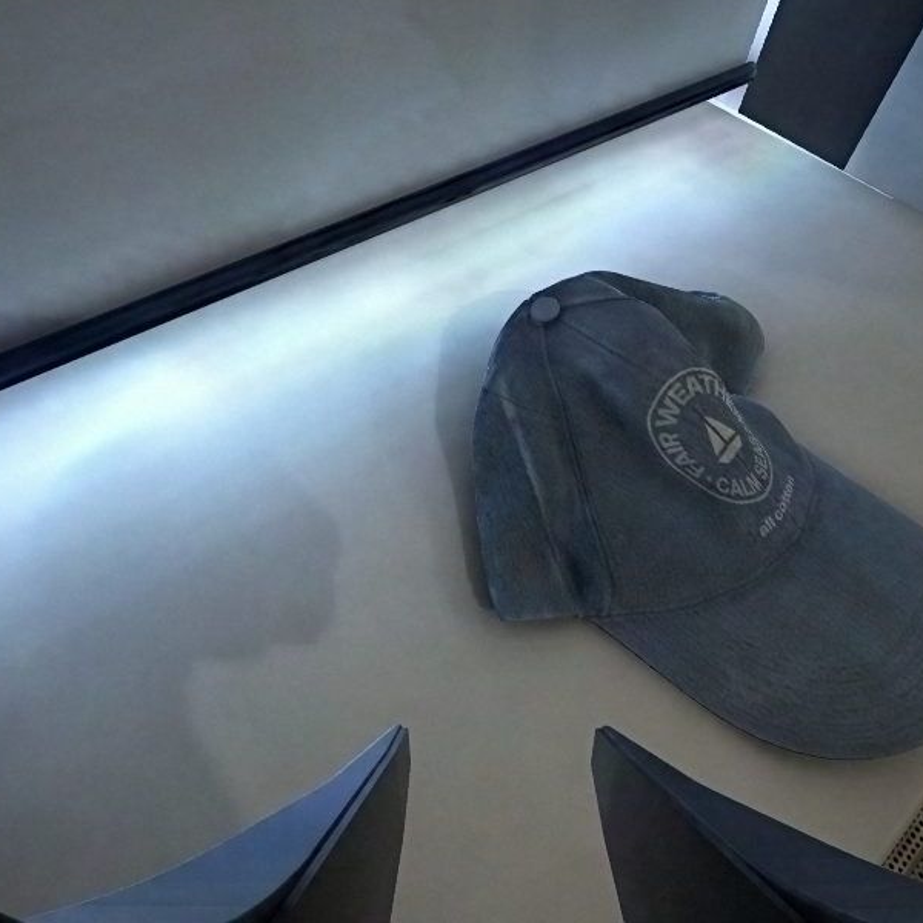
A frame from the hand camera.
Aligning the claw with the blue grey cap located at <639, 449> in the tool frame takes 6.6 cm right and 1.8 cm down.
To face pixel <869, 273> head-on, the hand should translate 27.3 cm right and 1.2 cm up.
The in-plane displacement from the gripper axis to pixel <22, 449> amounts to 23.9 cm left and 4.3 cm down.
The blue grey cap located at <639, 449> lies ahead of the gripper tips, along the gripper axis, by 15.1 cm.
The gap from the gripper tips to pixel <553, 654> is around 15.1 cm.
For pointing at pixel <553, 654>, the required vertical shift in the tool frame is down.
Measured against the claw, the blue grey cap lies right.
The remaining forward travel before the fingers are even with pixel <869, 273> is 35.1 cm.
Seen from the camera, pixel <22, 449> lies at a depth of 31.2 cm.
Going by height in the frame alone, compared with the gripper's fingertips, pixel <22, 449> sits higher.
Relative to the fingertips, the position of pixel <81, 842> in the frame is lower.
